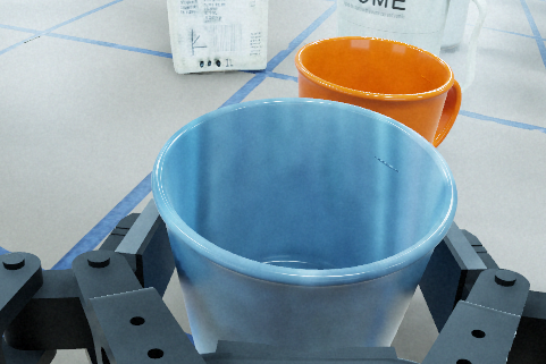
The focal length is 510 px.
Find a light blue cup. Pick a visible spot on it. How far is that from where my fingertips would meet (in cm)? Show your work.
Where the fingertips would meet: at (299, 235), depth ~ 14.7 cm
Light blue cup: at (266, 246), depth ~ 17.7 cm
Ahead = object depth - fingertip depth = 17.7 - 14.7 = 3.0 cm
Right of the fingertips ~ -1.1 cm
Down from the fingertips ~ 1.1 cm
Distance = sqrt(ahead**2 + right**2 + down**2) = sqrt(3.0**2 + (-1.1)**2 + 1.1**2) = 3.4 cm
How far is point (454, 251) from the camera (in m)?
0.116
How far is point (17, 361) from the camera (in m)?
0.089
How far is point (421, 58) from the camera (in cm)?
25.7
